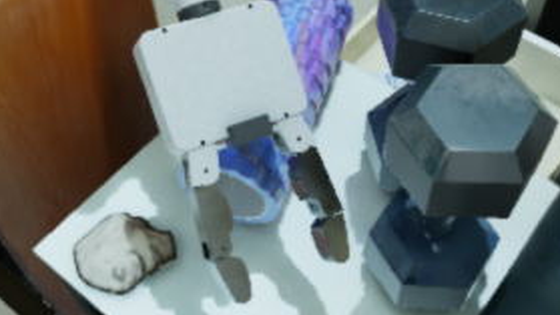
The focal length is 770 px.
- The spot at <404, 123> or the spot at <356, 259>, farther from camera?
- the spot at <356, 259>
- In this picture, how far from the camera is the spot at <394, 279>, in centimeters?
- 87.9 centimeters
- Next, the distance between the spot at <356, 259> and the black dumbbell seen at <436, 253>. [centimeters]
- 13.9 centimeters
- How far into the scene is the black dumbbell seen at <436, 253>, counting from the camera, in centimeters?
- 86.1 centimeters
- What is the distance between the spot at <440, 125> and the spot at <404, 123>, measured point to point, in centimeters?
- 3.4 centimeters
